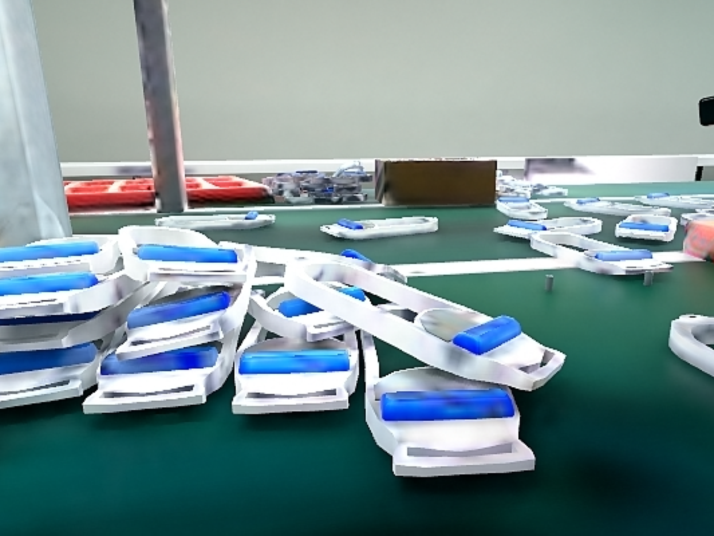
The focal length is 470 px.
distance camera the piled buckle at pixel (166, 324)
Options: 4.4 inches | 2.2 inches | 8.7 inches
8.7 inches
depth from camera for the point at (200, 198)
Options: 32.4 inches | 16.2 inches
32.4 inches
What's the distance between the piled buckle at pixel (166, 324) and the point at (233, 475)?
Options: 7.0 inches | 1.8 inches | 3.5 inches
3.5 inches
Taking depth into account, what's the distance between the point at (204, 511) and the point at (295, 481)?
1.1 inches.
Check whether the distance from the camera to the point at (523, 508) is below 9.6 inches.
Options: No | Yes
Yes
farther from camera: the point at (540, 284) or the point at (233, 475)?
Options: the point at (233, 475) | the point at (540, 284)
the point at (540, 284)
which is deeper the point at (123, 233) or the point at (204, 511)
Options: the point at (123, 233) | the point at (204, 511)
the point at (123, 233)
